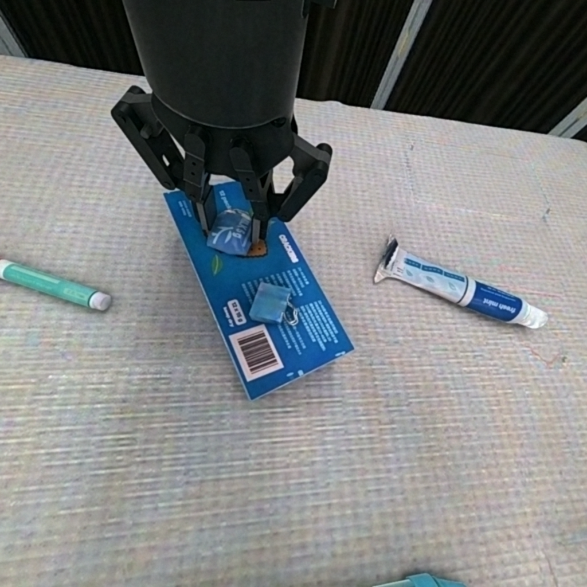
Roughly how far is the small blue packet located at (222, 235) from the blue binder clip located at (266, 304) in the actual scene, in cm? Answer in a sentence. My estimate is 8 centimetres.
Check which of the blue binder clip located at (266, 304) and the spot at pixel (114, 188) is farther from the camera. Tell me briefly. Probably the spot at pixel (114, 188).
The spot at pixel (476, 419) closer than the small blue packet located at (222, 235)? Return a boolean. False
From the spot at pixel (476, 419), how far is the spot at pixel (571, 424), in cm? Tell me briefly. Somewhere around 12 centimetres.
